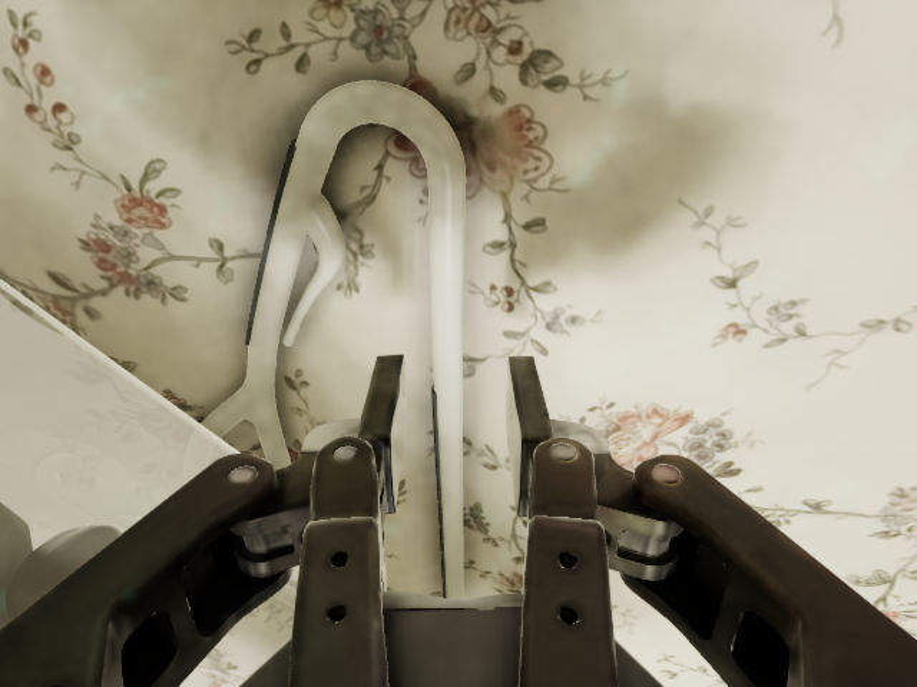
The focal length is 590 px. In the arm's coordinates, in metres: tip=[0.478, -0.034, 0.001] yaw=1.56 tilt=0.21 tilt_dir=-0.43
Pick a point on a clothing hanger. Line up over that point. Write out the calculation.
Clothing hanger: pixel (313, 162)
Going straight down, the gripper lands at: (466, 303)
Gap right in the image ≈ -0.041 m
Gap up in the image ≈ 0.049 m
Image right, in the arm's axes = (cos(yaw), sin(yaw)) = (cos(1.56), sin(1.56)) = (0.011, 1.000)
Image up, in the arm's axes = (-sin(yaw), cos(yaw)) = (-1.000, 0.011)
Move = gap right * image right + gap up * image up = -0.041 * (0.011, 1.000) + 0.049 * (-1.000, 0.011) = (-0.049, -0.040) m
New position = tip + move = (0.478, -0.034) + (-0.049, -0.040) = (0.429, -0.074) m
Length of the move = sqrt((-0.049)^2 + (-0.040)^2) = 0.063 m
Lined up to begin with (within 0.02 m)? 0.063 >= 0.02, so no
